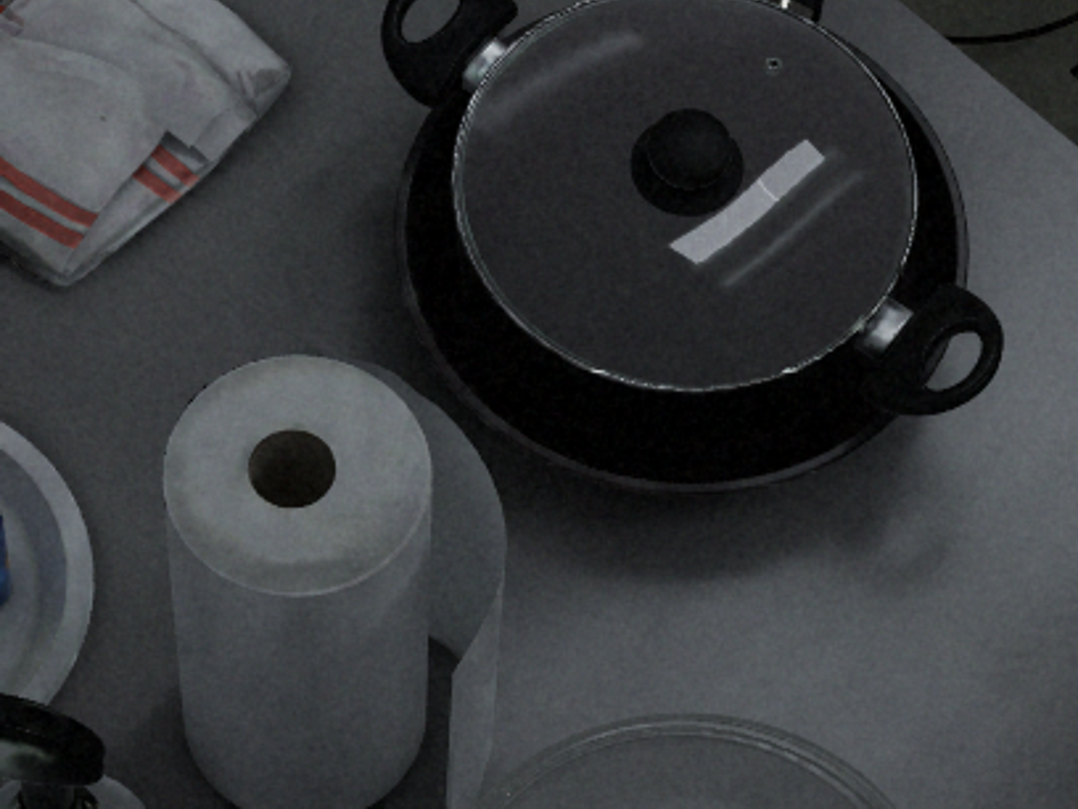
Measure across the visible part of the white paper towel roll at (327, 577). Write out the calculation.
Physical size: about 16.8 cm
Opposite edges: (172, 577), (504, 577)
Size in the image = 504 - 172 = 332 px
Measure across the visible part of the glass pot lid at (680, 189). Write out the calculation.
Physical size: about 24.7 cm
Opposite edges: (452, 189), (916, 189)
Size in the image = 916 - 452 = 464 px
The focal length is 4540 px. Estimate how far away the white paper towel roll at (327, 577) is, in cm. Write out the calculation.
Distance from the camera = focal length * physical size / size in the image = 4540 * 16.8 / 332 = 229.7 cm
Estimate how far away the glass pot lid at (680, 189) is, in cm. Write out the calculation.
Distance from the camera = focal length * physical size / size in the image = 4540 * 24.7 / 464 = 241.7 cm
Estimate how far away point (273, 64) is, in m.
2.54
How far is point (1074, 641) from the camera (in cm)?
242.4
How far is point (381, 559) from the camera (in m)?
2.11
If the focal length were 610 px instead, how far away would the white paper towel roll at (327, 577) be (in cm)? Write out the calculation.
Distance from the camera = focal length * physical size / size in the image = 610 * 16.8 / 332 = 30.9 cm
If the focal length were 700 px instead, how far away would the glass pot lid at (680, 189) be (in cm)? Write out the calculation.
Distance from the camera = focal length * physical size / size in the image = 700 * 24.7 / 464 = 37.3 cm
